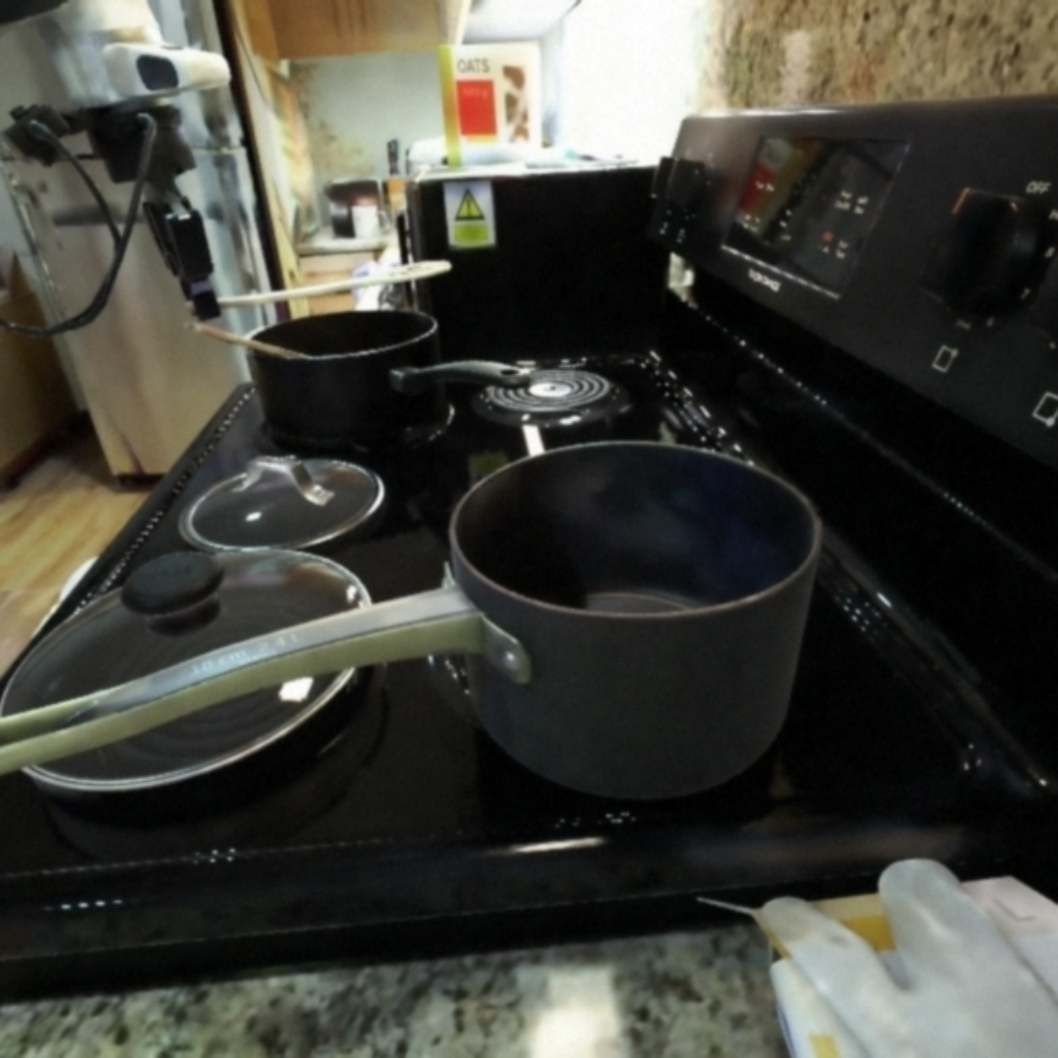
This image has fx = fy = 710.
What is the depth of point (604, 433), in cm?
74.9
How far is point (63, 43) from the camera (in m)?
0.542
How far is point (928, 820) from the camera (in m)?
0.322
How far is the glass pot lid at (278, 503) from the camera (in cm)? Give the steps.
True size ≈ 17.5 cm
Edge pixels: (187, 506), (381, 501)
Apparent size = √((381 − 187)² + (506 − 501)²) = 194 px
Depth = focal length × true size / apparent size = 710 × 17.5 / 194 = 64.0 cm
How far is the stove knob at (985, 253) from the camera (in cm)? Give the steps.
True size ≈ 4.3 cm
Edge pixels: (939, 231), (1024, 273)
Apparent size = √((1024 − 939)² + (273 − 231)²) = 95 px
Depth = focal length × true size / apparent size = 710 × 4.3 / 95 = 32.1 cm
